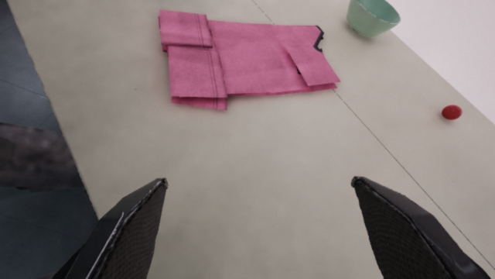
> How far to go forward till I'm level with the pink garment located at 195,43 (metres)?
0.274 meters.
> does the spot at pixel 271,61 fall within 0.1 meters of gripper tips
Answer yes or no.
No.
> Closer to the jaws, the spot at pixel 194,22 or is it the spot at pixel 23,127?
The spot at pixel 194,22.
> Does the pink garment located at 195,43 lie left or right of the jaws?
Left.
